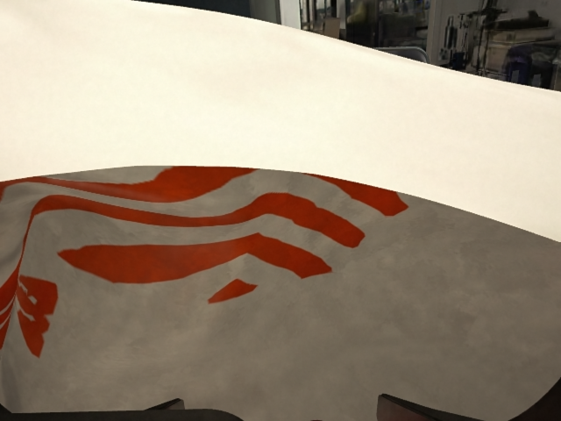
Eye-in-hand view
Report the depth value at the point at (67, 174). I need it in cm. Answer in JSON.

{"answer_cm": 8.3}

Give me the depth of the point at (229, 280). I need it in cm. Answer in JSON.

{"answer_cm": 18.1}

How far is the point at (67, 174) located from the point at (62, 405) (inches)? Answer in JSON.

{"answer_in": 7.3}

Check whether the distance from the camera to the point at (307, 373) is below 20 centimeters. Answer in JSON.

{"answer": false}

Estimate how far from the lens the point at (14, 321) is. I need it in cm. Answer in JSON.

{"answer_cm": 21.2}

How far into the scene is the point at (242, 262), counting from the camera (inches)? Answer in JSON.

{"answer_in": 7.1}

